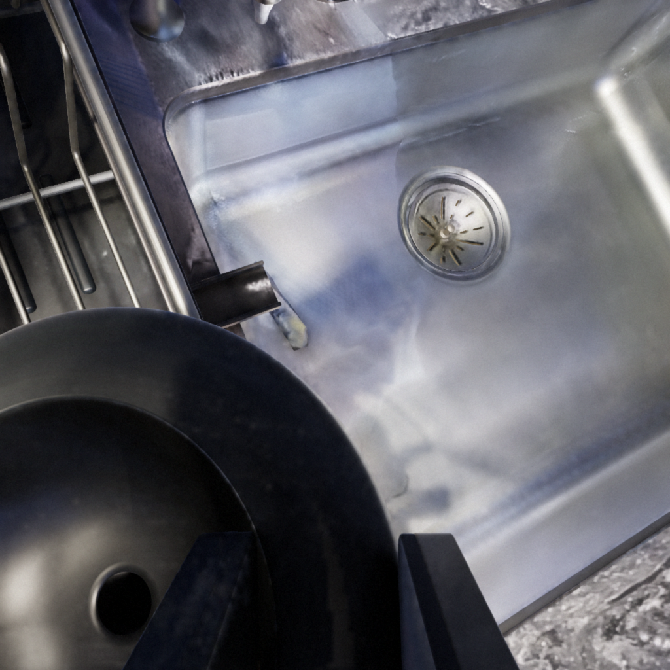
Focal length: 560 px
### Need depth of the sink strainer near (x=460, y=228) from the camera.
about 58.9 centimeters

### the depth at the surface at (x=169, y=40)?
about 36.1 centimeters

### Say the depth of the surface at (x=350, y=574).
about 6.6 centimeters

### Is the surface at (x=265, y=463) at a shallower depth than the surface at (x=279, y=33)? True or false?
true

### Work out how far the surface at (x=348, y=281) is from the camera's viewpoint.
about 51.4 centimeters

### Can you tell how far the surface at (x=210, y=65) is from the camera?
about 36.6 centimeters

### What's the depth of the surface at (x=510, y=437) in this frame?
about 51.8 centimeters

